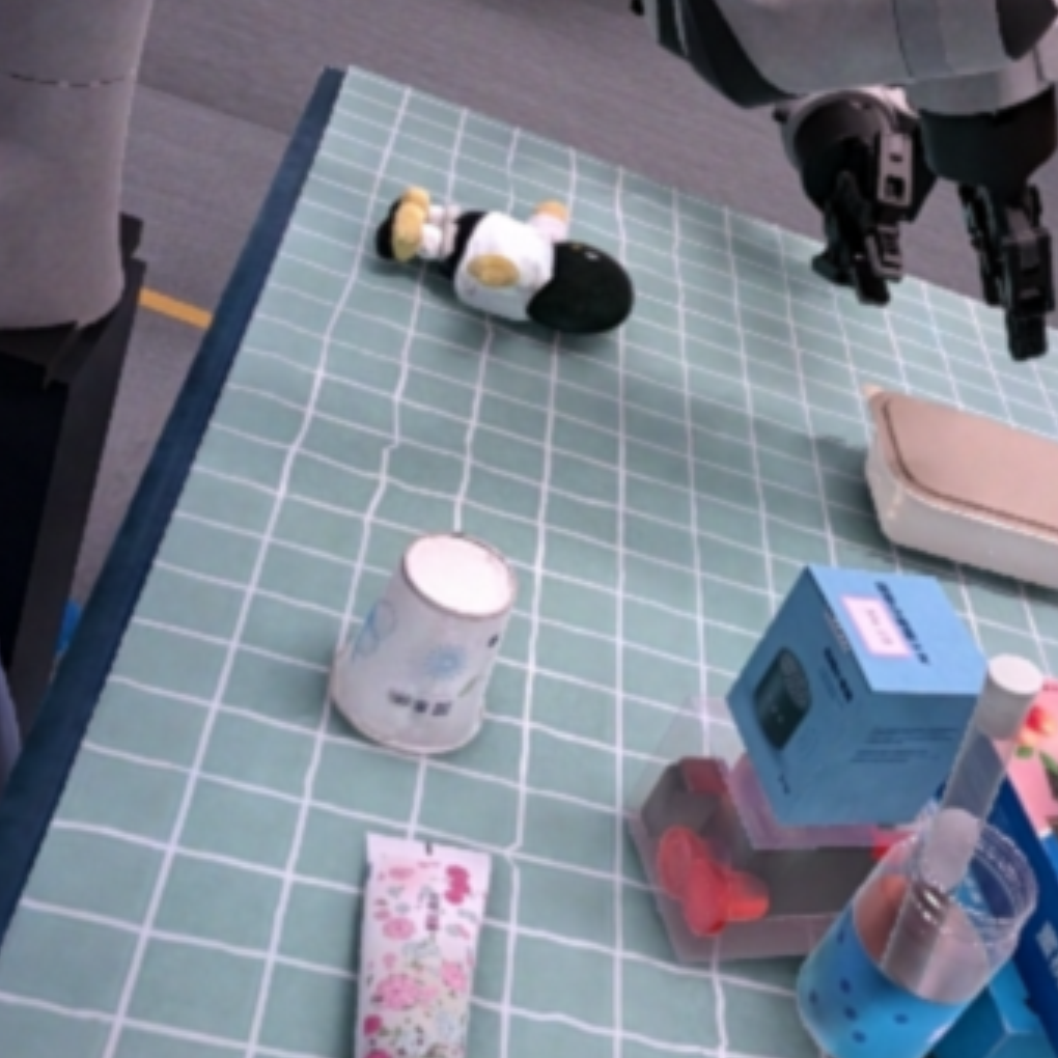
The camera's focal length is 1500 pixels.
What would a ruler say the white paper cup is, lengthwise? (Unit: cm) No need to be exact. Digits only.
10
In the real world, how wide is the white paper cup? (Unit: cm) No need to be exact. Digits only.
6
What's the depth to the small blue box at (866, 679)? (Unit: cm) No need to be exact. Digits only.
58
